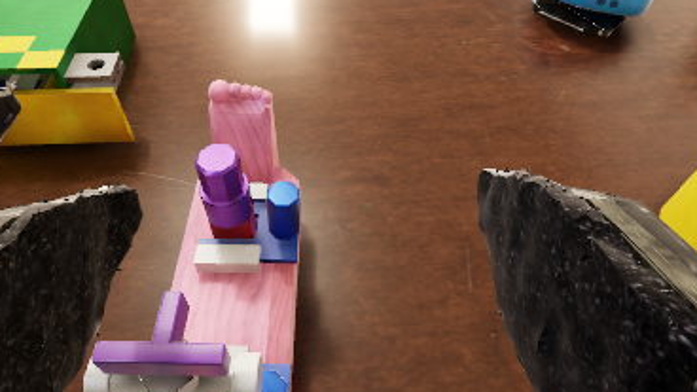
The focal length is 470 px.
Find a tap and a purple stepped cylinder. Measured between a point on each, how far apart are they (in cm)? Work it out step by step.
Tap: at (192, 381), depth ≈ 11.2 cm
Purple stepped cylinder: at (230, 184), depth ≈ 16.1 cm
Offset across the image ≈ 4.4 cm
Depth offset = 16.1 - 11.2 = 4.9 cm
Distance = √(offset across the image² + depth offset²) = √(4.4² + 4.9²) = 6.6 cm
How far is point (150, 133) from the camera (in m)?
0.29
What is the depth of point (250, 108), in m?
0.20
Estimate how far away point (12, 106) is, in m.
0.13
